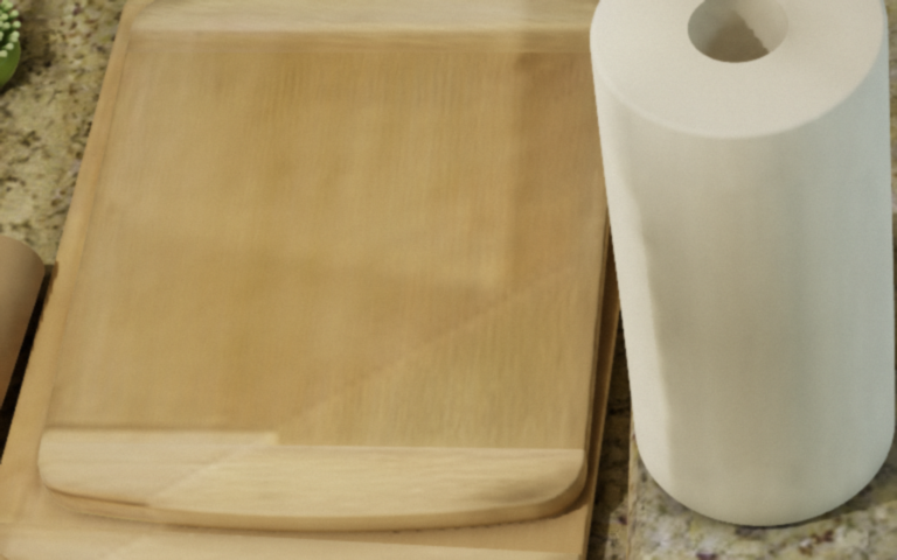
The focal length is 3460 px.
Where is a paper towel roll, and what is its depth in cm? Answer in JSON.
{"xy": [746, 128], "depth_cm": 140.7}
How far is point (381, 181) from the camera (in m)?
1.90
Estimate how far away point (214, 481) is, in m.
1.78
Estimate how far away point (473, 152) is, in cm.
190.1
